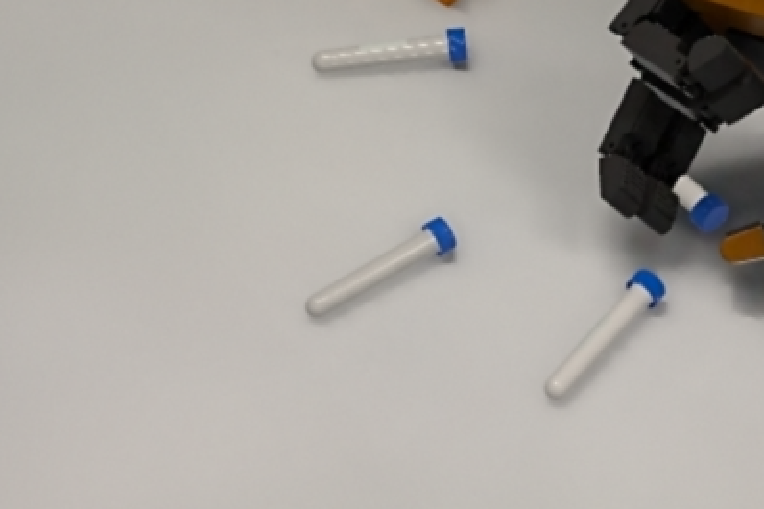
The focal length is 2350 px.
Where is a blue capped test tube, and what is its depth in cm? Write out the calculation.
Location: (338, 62)
Endpoints: (311, 62), (448, 46)
Apparent size = √((448 - 311)² + (62 - 46)²) = 138 px
Physical size ≈ 8.9 cm
Depth = focal length × physical size / apparent size = 2350 × 8.9 / 138 = 151.6 cm
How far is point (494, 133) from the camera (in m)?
1.484
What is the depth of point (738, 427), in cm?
135.5
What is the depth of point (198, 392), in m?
1.375
